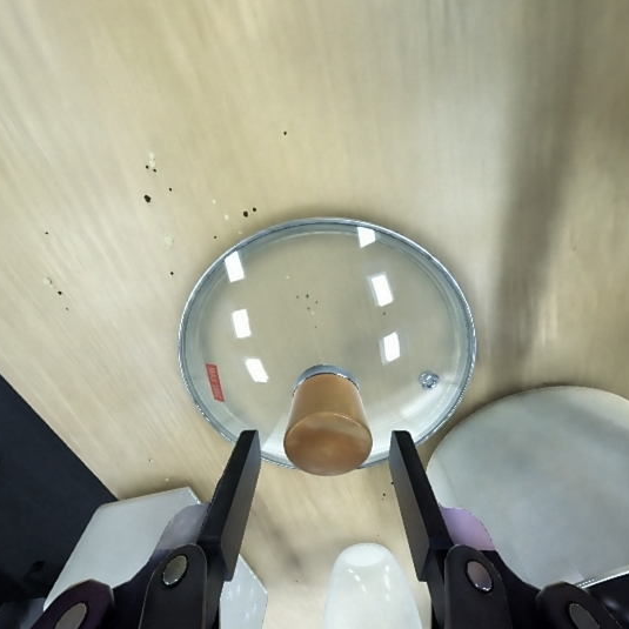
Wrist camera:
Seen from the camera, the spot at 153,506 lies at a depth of 18.2cm.
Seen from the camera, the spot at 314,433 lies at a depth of 8.6cm.
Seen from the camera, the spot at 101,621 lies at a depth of 5.2cm.
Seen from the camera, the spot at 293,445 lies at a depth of 8.9cm.
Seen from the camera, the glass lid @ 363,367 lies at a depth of 11.2cm.
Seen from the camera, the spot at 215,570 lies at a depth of 6.5cm.
